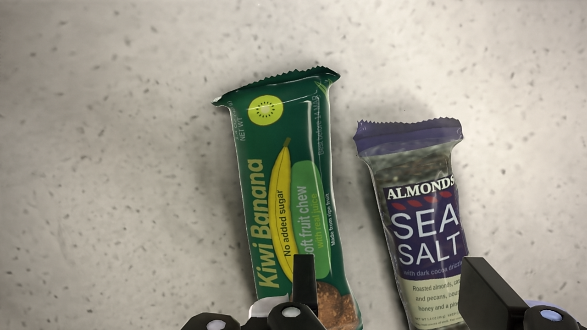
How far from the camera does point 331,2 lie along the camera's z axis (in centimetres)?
20.3

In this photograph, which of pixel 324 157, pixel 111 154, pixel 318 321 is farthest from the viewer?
pixel 111 154

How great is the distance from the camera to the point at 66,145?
224 millimetres

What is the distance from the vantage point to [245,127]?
19.2 cm

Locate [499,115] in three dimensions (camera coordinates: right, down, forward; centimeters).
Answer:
(9.2, -2.2, 20.8)

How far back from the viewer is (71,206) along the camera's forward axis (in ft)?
0.757

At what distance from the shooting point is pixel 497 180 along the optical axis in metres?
0.214

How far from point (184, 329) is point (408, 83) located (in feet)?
0.478

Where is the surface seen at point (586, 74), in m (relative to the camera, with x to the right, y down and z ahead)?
(0.127, -0.040, 0.202)

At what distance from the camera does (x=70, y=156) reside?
225mm

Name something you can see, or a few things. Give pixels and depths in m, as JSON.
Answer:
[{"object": "purple snack bar", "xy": [424, 257], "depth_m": 0.203}]

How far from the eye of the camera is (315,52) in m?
0.207

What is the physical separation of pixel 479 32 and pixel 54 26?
0.626 ft

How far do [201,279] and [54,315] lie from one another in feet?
0.271

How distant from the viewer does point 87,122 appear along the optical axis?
22.1 centimetres

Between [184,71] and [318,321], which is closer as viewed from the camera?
[318,321]

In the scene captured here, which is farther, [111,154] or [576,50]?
[111,154]

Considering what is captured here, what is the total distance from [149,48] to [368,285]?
0.504 ft
